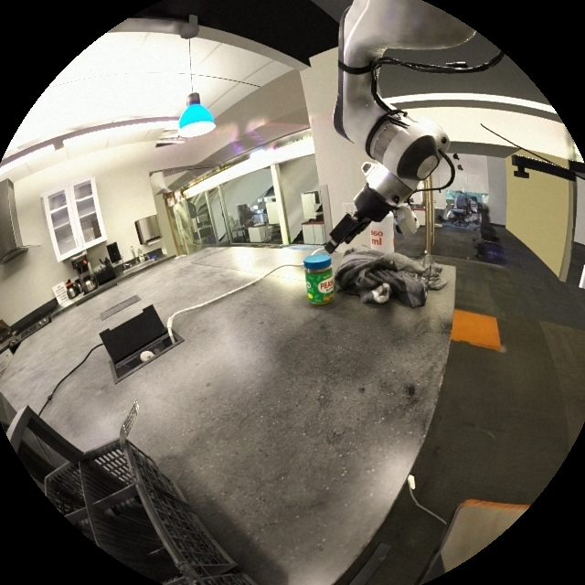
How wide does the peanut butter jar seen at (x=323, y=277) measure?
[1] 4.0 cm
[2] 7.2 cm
2
